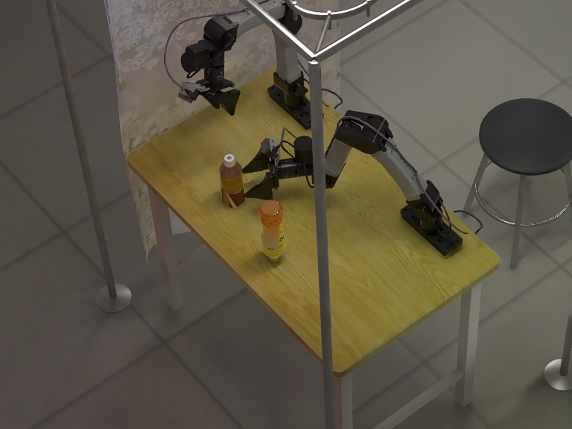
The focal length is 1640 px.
Is the distance from the camera to pixel (24, 237) smaller than the distance from the camera to the tea bottle @ (232, 176)?

nope

Checking: how far is the stool @ (517, 128) from the drink bottle @ (272, 217)? Round it. Don't use digits.

one hundred seventeen centimetres

In this picture, how far from the camera is the drink bottle @ (272, 217)? Round it. Don't use digits.

four hundred forty-two centimetres

Measure how far pixel (164, 226) and the tea bottle @ (232, 176) are from each other. Round it. Don't use digits.

fifty-three centimetres

Range to the stool @ (517, 128)? Round it. Don't use digits.

five hundred twenty-four centimetres

depth of pixel (115, 265)
Round it. Don't use digits.

five hundred fifty-five centimetres

Please report the distance between the lens and pixel (528, 319). Round it. Don't use digits.

five hundred thirty-four centimetres

What distance separates pixel (164, 226) from the camera? Round it. Don't use digits.

five hundred eight centimetres

